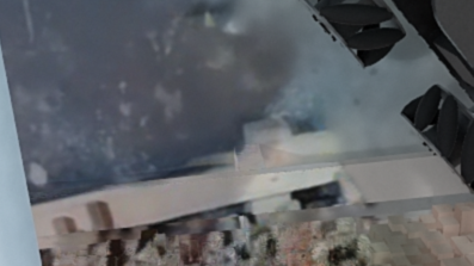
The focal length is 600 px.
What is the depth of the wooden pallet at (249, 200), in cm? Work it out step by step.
Physical size ≈ 15.9 cm
Opposite edges: (238, 145), (256, 231)
Size in pixels = √((256 - 238)² + (231 - 145)²) = 88 px
Distance from the camera = focal length × physical size / size in pixels = 600 × 15.9 / 88 = 108.4 cm
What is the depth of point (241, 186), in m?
1.00
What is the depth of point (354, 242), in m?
0.95
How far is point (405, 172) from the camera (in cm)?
99.2
